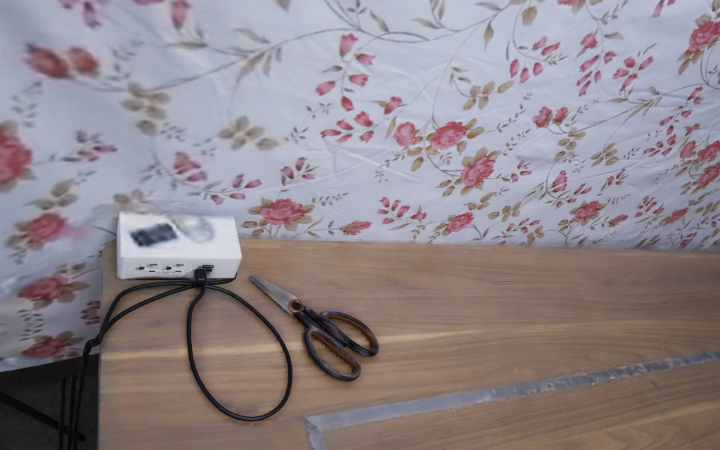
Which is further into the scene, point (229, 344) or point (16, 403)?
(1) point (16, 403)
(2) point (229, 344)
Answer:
1
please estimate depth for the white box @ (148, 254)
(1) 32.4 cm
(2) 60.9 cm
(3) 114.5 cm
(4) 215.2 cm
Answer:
2
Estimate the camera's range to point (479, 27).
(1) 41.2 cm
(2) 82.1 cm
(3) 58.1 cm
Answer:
3
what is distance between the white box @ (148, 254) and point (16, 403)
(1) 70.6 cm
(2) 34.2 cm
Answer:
1
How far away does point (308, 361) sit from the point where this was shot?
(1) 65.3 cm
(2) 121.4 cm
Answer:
1
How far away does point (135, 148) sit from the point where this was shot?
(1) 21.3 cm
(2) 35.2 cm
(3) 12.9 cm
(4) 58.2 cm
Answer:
4
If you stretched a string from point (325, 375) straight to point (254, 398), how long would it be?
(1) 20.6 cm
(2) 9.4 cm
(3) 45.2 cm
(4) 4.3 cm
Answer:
2
